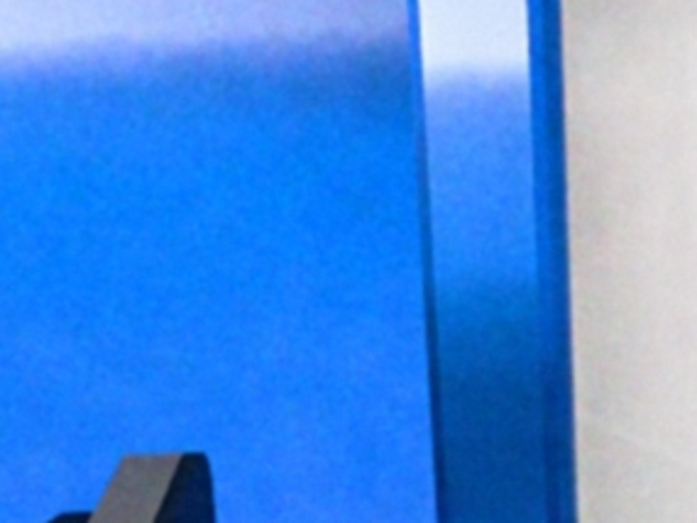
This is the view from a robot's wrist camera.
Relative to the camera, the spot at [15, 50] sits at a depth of 315 mm.
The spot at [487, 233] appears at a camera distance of 147 mm.
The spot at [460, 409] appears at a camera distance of 151 mm.
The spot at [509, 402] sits 150 mm from the camera.
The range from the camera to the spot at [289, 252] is 321 mm.
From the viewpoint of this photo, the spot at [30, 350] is 329 mm away.
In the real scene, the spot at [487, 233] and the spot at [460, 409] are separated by 15 mm, point to point.
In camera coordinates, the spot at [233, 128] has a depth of 316 mm.
